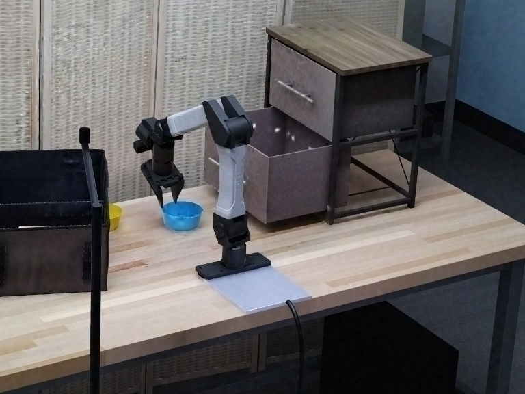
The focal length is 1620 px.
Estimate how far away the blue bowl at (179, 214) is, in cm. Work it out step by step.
True size ≈ 10.6 cm
Opposite edges: (163, 216), (201, 216)
Size in pixels = 201 - 163 = 38 px
Distance = focal length * true size / size in pixels = 1620 * 10.6 / 38 = 451.9 cm
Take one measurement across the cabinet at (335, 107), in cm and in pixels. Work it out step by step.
True size ≈ 62.9 cm
Opposite edges: (322, 219), (347, 15)
Size in pixels = sqrt((347 - 322)^2 + (219 - 15)^2) = 206 px
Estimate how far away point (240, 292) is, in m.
4.151
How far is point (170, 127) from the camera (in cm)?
428.4
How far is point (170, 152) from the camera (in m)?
4.360
